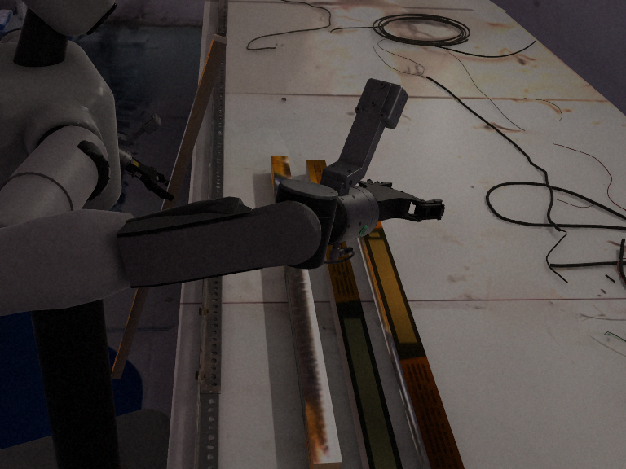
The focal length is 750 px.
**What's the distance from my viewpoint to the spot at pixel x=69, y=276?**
2.3 feet

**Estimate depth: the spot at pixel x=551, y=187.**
6.4 feet

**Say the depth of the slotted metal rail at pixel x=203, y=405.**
4.0 feet

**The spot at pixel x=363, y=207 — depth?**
2.6 feet

